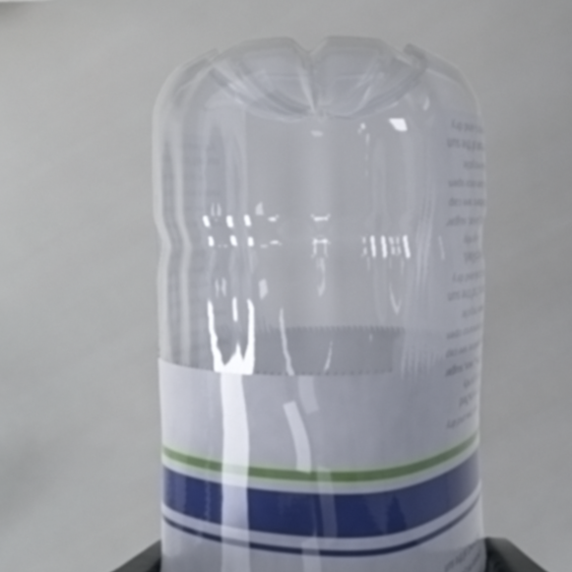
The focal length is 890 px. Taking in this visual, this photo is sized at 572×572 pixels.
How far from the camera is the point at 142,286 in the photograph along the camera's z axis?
260mm

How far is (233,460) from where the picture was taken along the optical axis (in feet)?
0.493

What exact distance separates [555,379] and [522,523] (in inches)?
2.02

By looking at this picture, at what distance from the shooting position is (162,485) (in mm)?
167

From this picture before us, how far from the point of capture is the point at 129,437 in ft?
0.902

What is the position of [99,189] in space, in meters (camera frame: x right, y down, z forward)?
(-0.051, -0.027, 0.251)

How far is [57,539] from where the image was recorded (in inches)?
11.27

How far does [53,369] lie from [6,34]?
0.095m

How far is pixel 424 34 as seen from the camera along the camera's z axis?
0.237 meters

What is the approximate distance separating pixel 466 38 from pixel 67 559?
20.0 centimetres

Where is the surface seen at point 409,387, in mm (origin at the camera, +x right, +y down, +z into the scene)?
(20, 17, 145)

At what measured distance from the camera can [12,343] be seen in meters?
0.266

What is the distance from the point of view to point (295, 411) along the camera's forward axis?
0.472 ft

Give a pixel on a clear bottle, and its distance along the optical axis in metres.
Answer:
[347, 189], 0.139 metres

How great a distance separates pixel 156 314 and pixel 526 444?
0.121 m
